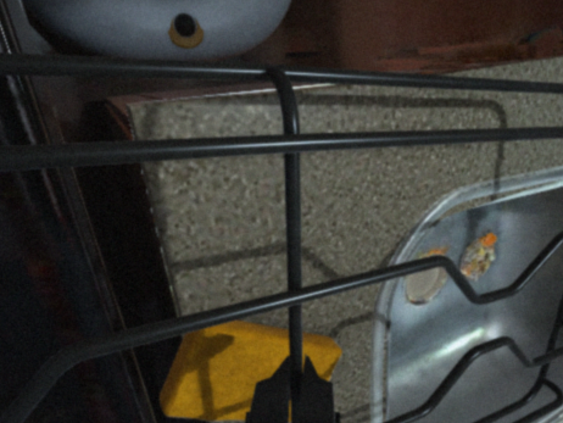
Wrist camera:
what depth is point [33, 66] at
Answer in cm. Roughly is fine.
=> 12 cm
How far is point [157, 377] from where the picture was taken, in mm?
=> 861 mm
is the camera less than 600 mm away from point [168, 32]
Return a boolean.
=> false
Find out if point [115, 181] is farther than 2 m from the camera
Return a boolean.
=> false
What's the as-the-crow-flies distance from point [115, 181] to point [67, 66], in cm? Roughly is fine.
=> 100 cm
